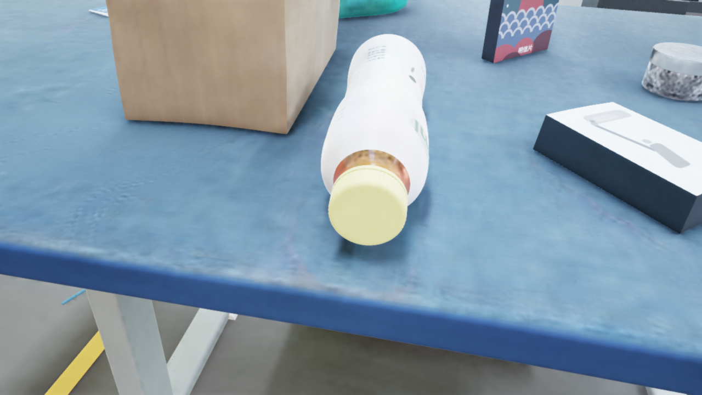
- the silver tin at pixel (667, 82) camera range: 48 cm.
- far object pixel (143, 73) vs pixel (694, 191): Pixel (143, 73).
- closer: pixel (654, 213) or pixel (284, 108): Pixel (654, 213).
